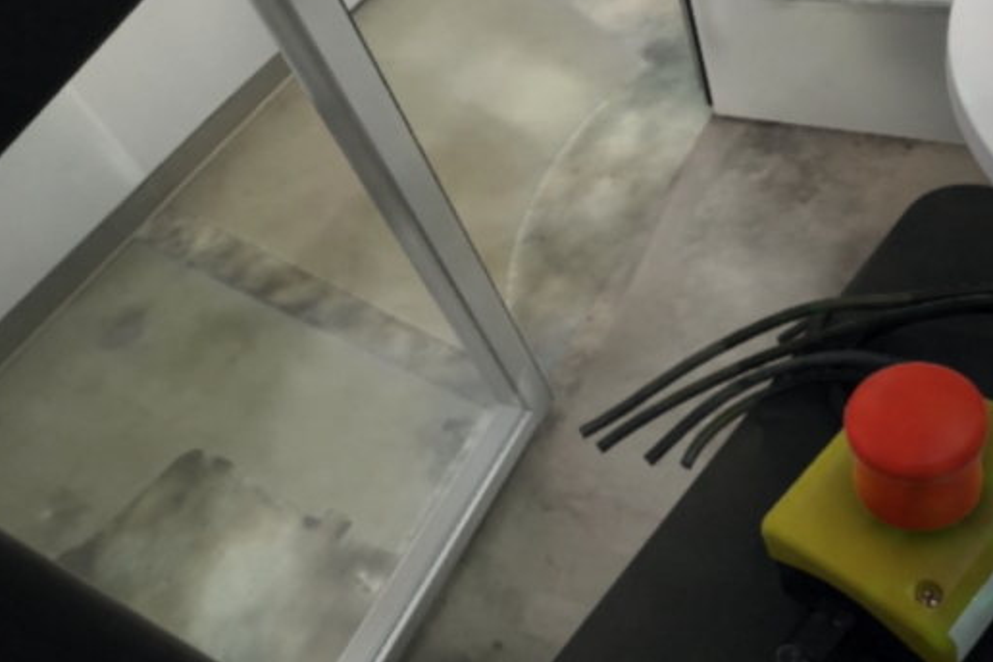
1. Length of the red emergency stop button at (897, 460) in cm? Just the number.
5.0
